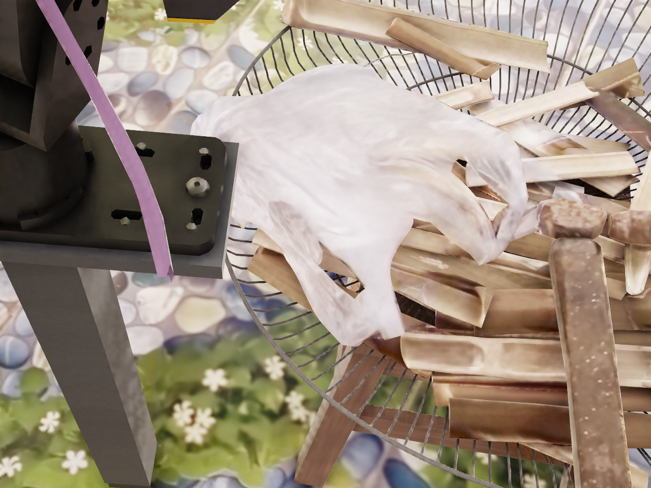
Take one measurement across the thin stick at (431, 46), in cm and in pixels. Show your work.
Physical span ≈ 9.6 cm
Edge pixels: (389, 27), (492, 74)
Apparent span = √((492 − 389)² + (74 − 27)²) = 113 px
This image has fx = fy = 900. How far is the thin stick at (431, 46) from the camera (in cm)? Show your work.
Depth = focal length × physical span / apparent span = 900 × 9.6 / 113 = 76.5 cm
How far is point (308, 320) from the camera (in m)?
0.95
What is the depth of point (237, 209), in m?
0.61
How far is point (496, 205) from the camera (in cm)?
69.2
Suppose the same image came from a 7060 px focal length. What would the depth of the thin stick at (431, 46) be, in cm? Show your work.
Depth = focal length × physical span / apparent span = 7060 × 9.6 / 113 = 599.8 cm
